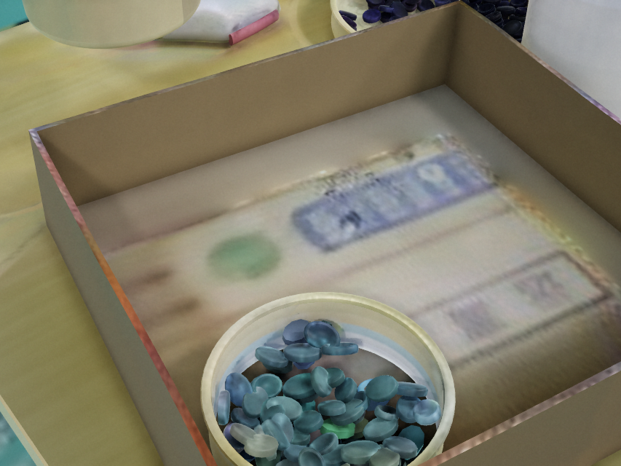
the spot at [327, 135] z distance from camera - 0.64 meters
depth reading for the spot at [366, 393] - 0.45 meters
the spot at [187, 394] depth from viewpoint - 0.47 meters
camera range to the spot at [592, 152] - 0.57 meters
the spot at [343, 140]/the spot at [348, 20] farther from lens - the spot at [348, 20]
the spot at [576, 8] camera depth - 0.59 meters
